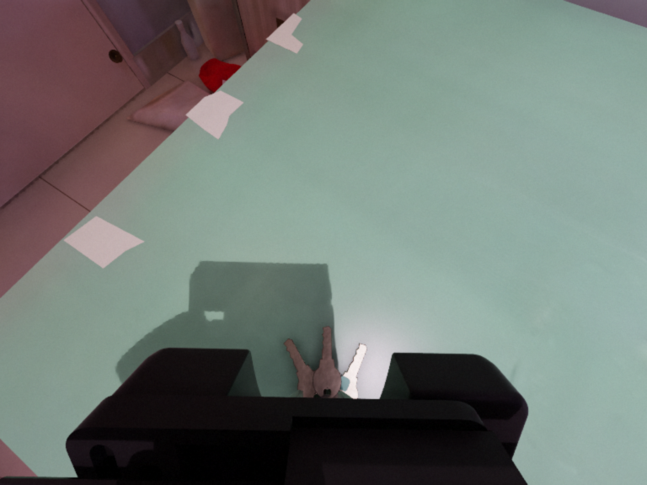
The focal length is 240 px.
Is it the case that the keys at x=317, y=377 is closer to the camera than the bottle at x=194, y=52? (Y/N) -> Y.
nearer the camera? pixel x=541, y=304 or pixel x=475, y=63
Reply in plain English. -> Pixel x=541, y=304 is in front.
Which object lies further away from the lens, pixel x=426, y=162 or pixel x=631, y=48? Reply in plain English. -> Pixel x=631, y=48 sits farther back.
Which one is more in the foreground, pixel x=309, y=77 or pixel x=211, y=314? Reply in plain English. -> That would be pixel x=211, y=314.
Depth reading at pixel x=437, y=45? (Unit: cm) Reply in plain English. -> Its depth is about 27.3 cm.
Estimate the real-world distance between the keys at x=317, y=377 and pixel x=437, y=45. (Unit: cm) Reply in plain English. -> Straight line: 35.8 cm.
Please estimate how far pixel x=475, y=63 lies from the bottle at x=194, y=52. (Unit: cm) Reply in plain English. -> roughly 117.3 cm
